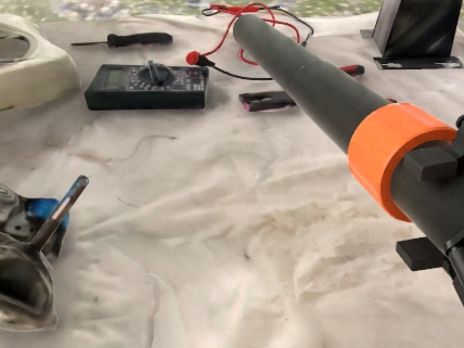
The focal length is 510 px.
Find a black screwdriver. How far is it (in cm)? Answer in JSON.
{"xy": [149, 40], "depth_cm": 67.9}
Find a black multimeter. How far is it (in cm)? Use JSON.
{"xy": [159, 94], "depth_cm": 57.2}
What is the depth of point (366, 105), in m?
0.326
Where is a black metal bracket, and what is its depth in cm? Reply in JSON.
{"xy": [430, 35], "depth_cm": 65.2}
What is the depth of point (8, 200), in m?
0.400
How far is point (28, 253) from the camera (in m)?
0.355
